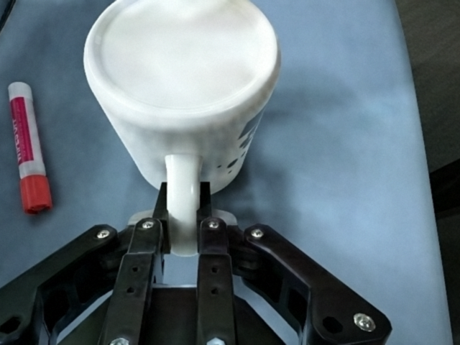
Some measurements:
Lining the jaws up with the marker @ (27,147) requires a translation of 12 cm left and 1 cm up.
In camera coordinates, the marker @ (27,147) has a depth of 22 cm.
